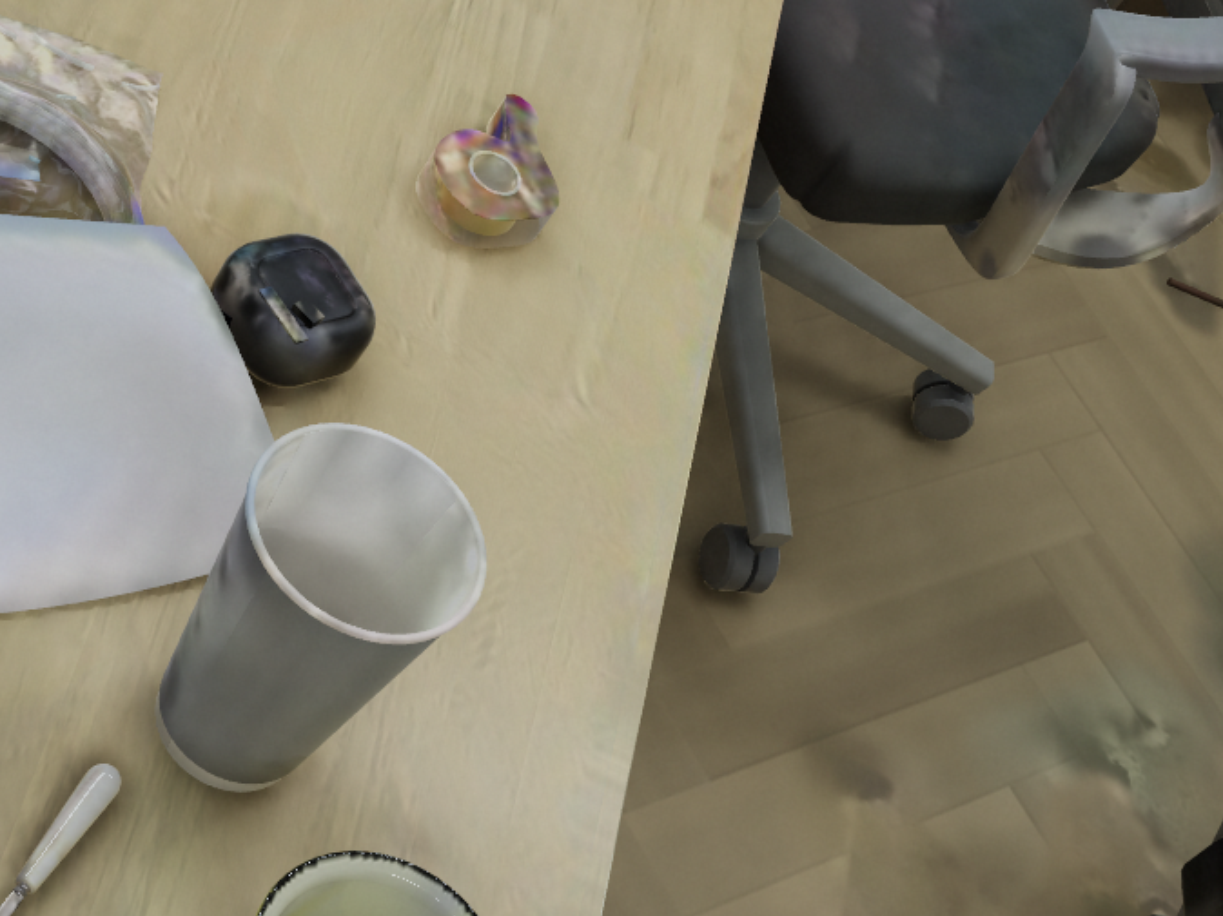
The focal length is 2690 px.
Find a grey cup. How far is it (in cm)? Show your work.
Pixel: (296, 572)
Edges: (230, 526), (377, 692)
Span in the image = sqrt((377 - 230)^2 + (692 - 526)^2) = 222 px
Physical span ≈ 8.0 cm
Depth = focal length * physical span / span in the image = 2690 * 8.0 / 222 = 96.9 cm
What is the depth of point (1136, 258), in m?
1.98
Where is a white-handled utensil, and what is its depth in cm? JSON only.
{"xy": [42, 858], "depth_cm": 95.3}
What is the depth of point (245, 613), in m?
0.93
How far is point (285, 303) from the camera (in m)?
1.13
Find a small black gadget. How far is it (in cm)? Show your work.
Pixel: (271, 323)
Edges: (265, 239), (328, 378)
Span in the image = sqrt((328 - 265)^2 + (378 - 239)^2) = 153 px
Physical span ≈ 6.5 cm
Depth = focal length * physical span / span in the image = 2690 * 6.5 / 153 = 114.3 cm
